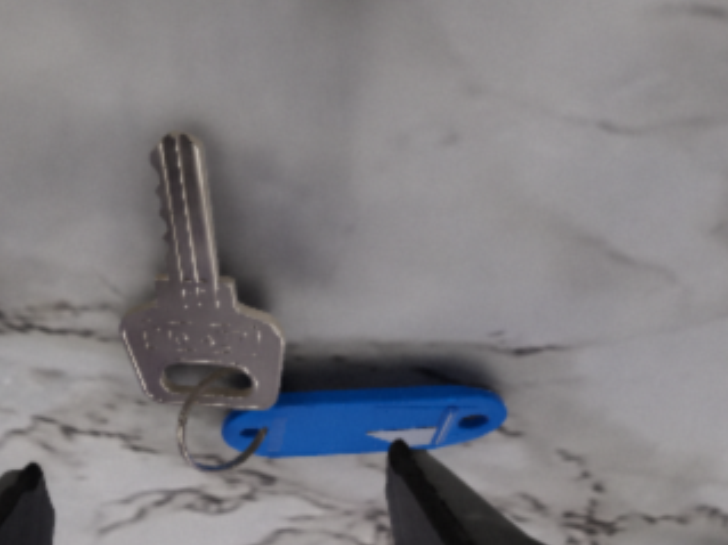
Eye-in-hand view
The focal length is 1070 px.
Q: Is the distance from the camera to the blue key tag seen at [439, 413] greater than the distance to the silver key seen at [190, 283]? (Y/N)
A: Y
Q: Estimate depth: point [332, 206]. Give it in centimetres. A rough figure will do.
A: 16 cm or so.
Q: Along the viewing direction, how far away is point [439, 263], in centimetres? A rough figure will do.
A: About 17 cm from the camera.
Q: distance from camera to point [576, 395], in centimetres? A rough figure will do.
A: Around 20 cm.
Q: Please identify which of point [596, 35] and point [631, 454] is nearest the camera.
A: Point [596, 35], by the look of it.
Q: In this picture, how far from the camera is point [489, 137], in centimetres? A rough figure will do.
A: Depth: 15 cm.
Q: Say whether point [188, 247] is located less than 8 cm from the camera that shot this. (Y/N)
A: N
